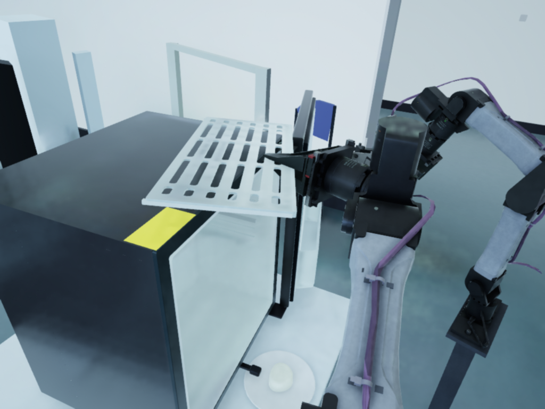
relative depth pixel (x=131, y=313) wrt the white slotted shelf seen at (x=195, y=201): 8.4 cm
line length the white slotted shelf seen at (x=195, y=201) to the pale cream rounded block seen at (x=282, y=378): 55.8 cm
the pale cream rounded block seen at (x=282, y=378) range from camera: 81.5 cm
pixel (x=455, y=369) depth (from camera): 109.3 cm
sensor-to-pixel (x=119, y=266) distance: 46.6 cm
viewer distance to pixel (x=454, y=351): 107.3 cm
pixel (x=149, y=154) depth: 66.3 cm
